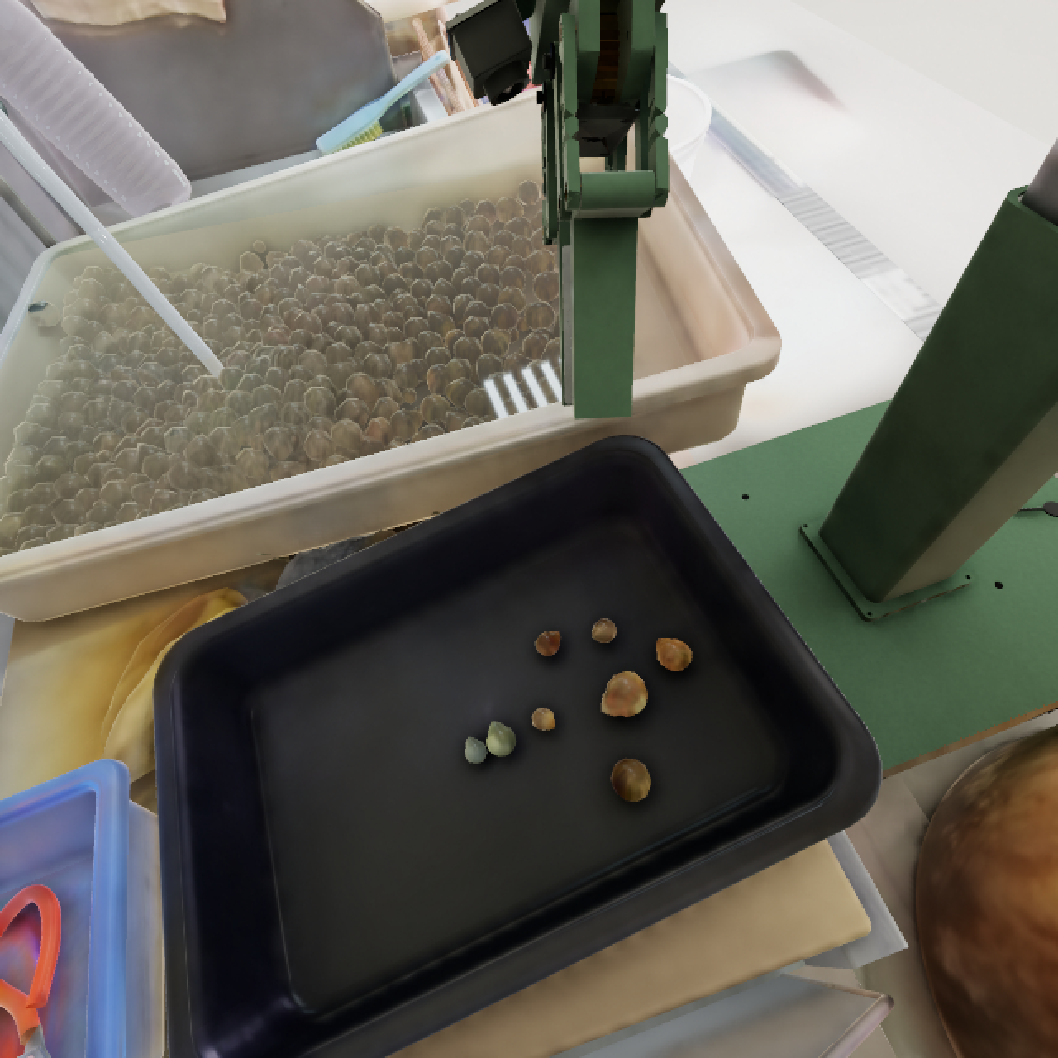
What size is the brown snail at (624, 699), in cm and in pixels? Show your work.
True span: about 2.5 cm
Edge pixels: (624, 671), (624, 717)
Span in pixels = 717 - 671 = 46 px
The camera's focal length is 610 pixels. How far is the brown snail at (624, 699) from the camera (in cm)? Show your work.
Distance from the camera = focal length * true span / span in pixels = 610 * 2.5 / 46 = 33.2 cm
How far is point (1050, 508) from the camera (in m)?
0.954
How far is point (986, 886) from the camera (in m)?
0.789
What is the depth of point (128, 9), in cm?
75.3
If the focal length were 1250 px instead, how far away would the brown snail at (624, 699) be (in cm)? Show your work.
Distance from the camera = focal length * true span / span in pixels = 1250 * 2.5 / 46 = 67.9 cm
